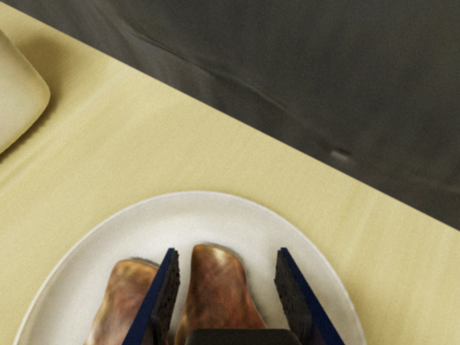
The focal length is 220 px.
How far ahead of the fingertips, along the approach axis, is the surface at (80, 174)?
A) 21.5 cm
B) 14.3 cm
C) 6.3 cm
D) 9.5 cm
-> D
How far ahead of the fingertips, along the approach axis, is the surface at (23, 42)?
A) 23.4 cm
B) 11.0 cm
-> A
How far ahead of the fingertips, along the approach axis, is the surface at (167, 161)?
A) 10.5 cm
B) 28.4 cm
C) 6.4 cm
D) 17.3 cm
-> A
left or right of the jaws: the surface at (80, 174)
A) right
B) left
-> B
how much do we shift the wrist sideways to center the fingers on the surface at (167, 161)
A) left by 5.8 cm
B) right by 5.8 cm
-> A
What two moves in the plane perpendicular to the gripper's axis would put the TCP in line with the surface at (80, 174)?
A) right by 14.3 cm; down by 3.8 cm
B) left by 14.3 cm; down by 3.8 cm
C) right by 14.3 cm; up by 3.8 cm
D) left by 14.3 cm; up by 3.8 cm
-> D
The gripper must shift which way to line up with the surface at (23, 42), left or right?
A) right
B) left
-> B
